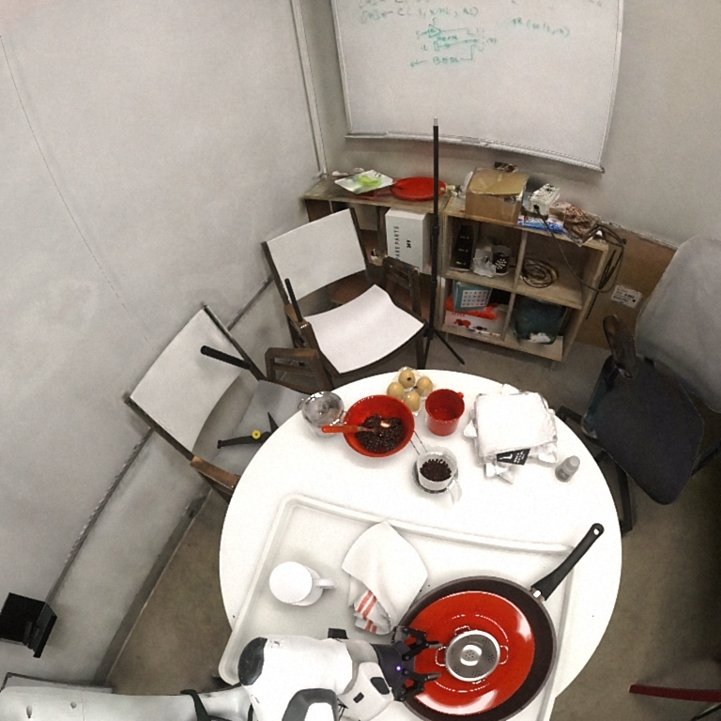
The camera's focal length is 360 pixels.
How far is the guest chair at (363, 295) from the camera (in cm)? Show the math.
Actual size ≈ 56.9 cm
Edges: (286, 320), (418, 278)
Size in pixels = √((418 − 286)² + (320 − 278)²) = 139 px
Depth = focal length × actual size ÷ size in pixels = 360 × 56.9 ÷ 139 = 147.4 cm
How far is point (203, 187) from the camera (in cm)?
106.8
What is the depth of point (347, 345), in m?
1.506
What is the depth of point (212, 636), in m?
1.088
